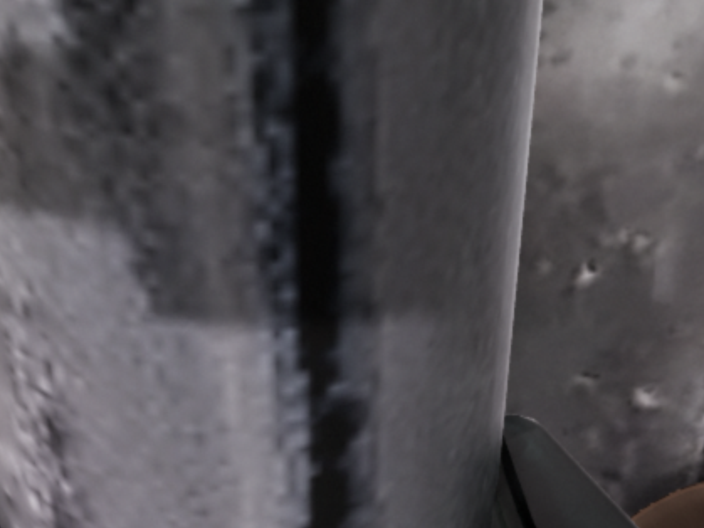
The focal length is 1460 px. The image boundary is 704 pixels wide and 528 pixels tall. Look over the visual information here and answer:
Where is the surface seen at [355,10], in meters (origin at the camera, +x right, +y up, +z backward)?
(0.000, 0.010, -0.058)

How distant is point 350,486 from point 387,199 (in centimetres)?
1.7

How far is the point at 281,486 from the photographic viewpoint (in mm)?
72

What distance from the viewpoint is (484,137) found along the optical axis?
6.7cm

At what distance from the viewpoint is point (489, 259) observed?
0.073 meters

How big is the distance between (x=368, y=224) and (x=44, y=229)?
15mm

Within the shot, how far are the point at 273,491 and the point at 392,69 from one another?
2.3cm

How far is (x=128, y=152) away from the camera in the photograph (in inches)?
2.39

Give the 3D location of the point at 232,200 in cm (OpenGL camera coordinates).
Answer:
(-0.5, 0.3, -6.2)

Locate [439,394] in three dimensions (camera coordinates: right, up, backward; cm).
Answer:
(0.4, -0.7, -7.4)

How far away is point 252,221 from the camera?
0.206 ft

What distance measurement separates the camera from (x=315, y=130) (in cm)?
6.1

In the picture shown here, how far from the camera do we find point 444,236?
68mm

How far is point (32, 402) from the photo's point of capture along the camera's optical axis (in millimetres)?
73

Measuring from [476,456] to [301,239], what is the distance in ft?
0.075

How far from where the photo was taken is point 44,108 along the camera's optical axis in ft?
0.199
